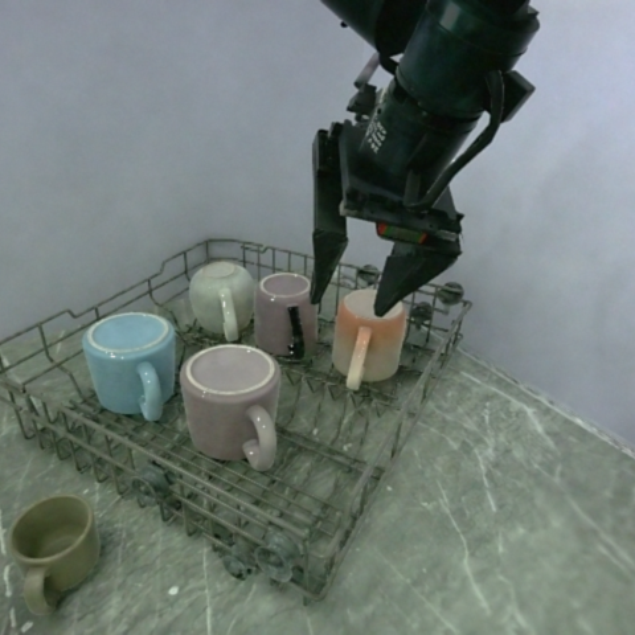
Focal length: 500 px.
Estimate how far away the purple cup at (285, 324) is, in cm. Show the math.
Physical span ~ 11.7 cm
Edges: (285, 272), (285, 355)
Span in the image = 355 - 272 = 83 px
Depth = focal length * physical span / span in the image = 500 * 11.7 / 83 = 70.5 cm
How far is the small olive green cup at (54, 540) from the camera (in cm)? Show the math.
Physical span ~ 7.6 cm
Edges: (41, 499), (70, 588)
Span in the image = sqrt((70 - 41)**2 + (588 - 499)**2) = 94 px
Depth = focal length * physical span / span in the image = 500 * 7.6 / 94 = 40.4 cm
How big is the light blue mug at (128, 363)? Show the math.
Physical span ~ 12.1 cm
Edges: (128, 313), (128, 414)
Span in the image = 414 - 313 = 101 px
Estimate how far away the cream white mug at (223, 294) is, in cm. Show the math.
Physical span ~ 10.6 cm
Edges: (205, 329), (239, 265)
Span in the image = sqrt((239 - 205)**2 + (329 - 265)**2) = 72 px
Depth = focal length * physical span / span in the image = 500 * 10.6 / 72 = 73.6 cm
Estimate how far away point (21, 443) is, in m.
0.562
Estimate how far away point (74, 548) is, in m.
0.389
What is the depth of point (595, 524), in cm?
46.2
